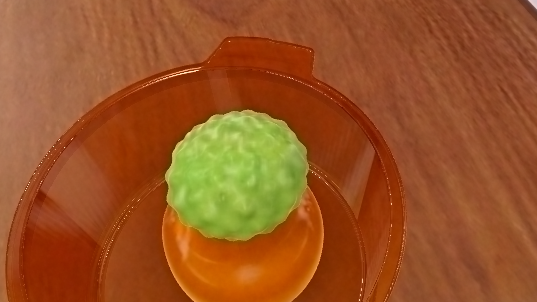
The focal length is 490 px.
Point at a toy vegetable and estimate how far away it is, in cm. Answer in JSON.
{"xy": [249, 246], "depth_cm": 11.2}
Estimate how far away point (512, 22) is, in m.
0.193
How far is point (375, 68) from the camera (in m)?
0.181
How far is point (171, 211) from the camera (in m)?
0.124
